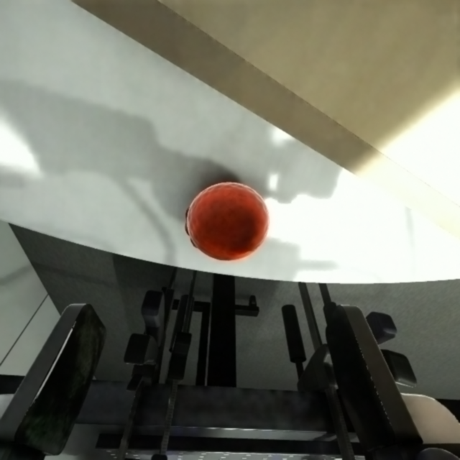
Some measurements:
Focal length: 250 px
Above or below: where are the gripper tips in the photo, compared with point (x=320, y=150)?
below
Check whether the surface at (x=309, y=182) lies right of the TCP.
yes
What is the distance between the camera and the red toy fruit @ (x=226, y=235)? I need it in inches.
4.4 inches
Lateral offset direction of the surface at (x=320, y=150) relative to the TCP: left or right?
right
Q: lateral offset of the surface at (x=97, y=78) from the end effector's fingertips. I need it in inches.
left: 2.1 inches
